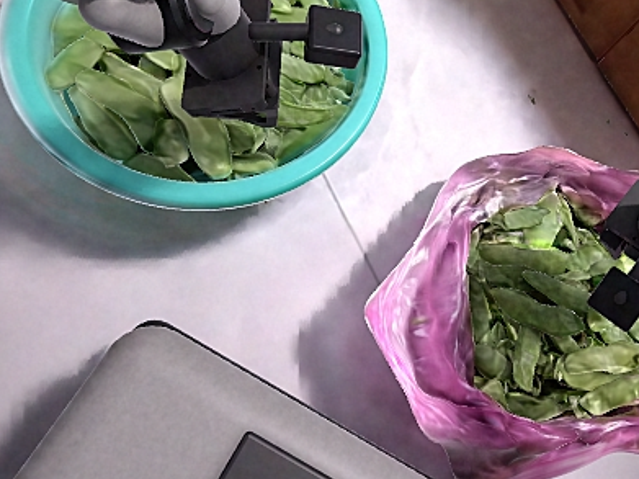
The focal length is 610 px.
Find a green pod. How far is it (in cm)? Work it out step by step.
Location: (520, 304)
Edges: (492, 295), (581, 331)
Apparent size = sqrt((581 - 492)^2 + (331 - 295)^2) = 96 px
Physical size: about 10.5 cm
Distance from the camera = focal length * physical size / apparent size = 610 * 10.5 / 96 = 66.7 cm
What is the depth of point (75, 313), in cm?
68.0
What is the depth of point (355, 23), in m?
0.471
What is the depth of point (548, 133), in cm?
92.9
